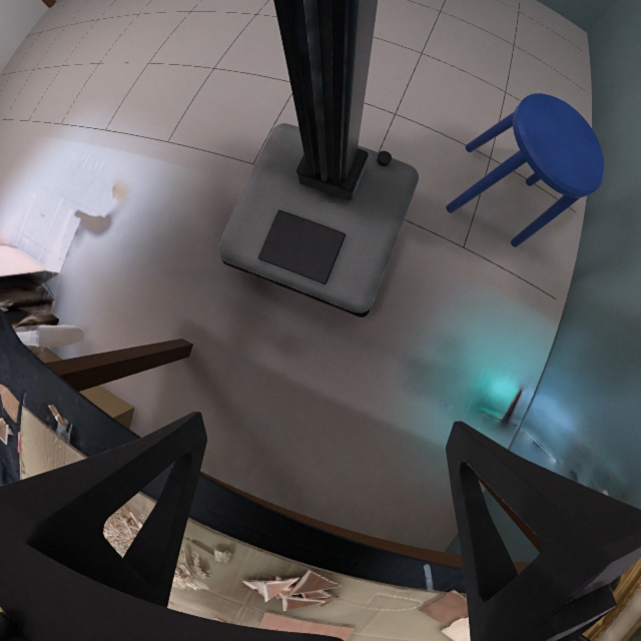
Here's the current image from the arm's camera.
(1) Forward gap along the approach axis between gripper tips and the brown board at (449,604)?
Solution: 3.8 centimetres
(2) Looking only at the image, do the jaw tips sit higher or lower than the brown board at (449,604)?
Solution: higher
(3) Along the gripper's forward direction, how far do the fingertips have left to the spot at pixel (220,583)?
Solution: 5.4 centimetres
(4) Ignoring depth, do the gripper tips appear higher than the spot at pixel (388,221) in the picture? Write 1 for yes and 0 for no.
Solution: 0
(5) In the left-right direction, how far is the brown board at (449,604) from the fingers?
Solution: 16.3 centimetres to the right
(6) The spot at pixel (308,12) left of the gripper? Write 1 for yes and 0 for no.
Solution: 1
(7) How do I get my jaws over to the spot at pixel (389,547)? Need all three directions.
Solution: 7.4 centimetres to the right / 29.1 centimetres down / 10.1 centimetres forward
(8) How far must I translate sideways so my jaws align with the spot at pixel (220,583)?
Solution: 12.8 centimetres to the left
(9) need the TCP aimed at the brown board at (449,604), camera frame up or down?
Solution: down
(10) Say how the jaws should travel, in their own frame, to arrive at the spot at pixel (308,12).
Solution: 2.7 centimetres to the left / 29.2 centimetres up / 27.5 centimetres forward
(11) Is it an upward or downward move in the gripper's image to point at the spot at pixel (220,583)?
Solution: down
